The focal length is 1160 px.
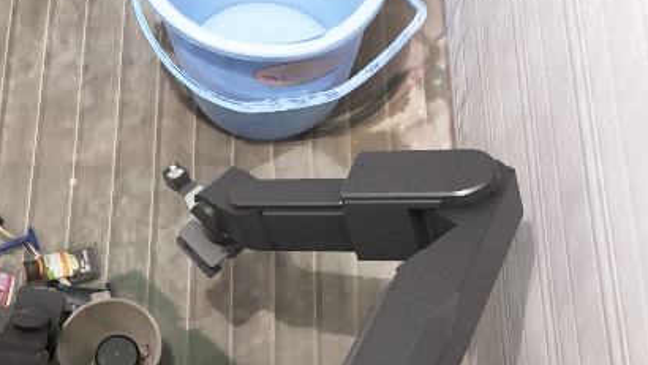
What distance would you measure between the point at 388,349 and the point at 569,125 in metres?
0.36

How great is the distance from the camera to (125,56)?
6.487 feet

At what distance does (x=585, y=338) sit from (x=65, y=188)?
96.1 cm

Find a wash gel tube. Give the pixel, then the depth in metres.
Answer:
(79,263), 1.777 metres

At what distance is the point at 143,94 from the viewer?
1.95 m

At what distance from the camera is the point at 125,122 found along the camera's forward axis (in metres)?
1.92

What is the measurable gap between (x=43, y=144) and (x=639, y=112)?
111.9 cm

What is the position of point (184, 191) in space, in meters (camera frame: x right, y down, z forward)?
(-0.179, 0.012, 1.486)

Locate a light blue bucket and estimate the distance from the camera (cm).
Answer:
(236, 18), 202.5 cm

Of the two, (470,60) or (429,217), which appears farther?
(470,60)

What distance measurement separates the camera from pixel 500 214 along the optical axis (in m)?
1.20

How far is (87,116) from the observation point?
1920mm

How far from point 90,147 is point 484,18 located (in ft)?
2.19

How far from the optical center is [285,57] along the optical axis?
1585 mm

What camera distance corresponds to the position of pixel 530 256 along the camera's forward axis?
1426 millimetres

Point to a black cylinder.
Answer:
[109,357]

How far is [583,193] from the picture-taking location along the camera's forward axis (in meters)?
1.21

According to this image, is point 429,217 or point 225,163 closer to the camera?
point 429,217

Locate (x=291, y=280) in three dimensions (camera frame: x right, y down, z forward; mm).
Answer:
(-51, 153, 1813)

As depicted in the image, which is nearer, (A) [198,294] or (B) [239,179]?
(B) [239,179]
